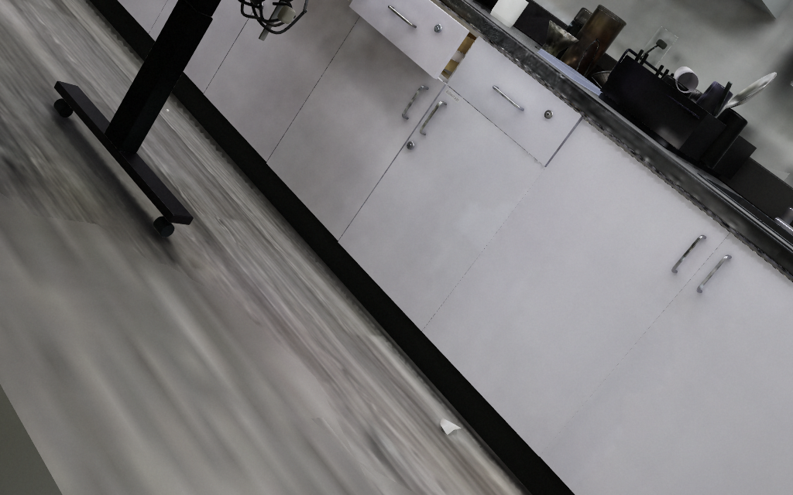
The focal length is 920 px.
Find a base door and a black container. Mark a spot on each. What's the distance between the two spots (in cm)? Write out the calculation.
Base door: pixel (567, 330), depth ≈ 227.1 cm
Black container: pixel (734, 119), depth ≈ 236.0 cm
Gap across the image ≈ 69.6 cm
Depth gap = 236.0 − 227.1 = 8.9 cm
Straight-line distance = √(gap across the image² + depth gap²) = √(69.6² + 8.9²) = 70.2 cm
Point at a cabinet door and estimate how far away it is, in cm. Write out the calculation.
Location: (393, 230)
Edge pixels: (377, 283), (496, 126)
Size in pixels = √((496 − 377)² + (283 − 126)²) = 197 px
Physical size ≈ 55.8 cm
Depth = focal length × physical size / size in pixels = 920 × 55.8 / 197 = 260.6 cm
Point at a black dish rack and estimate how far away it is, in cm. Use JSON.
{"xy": [650, 113], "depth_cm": 233.6}
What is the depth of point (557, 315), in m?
2.289
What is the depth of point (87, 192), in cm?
227.3
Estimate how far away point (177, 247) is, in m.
2.322
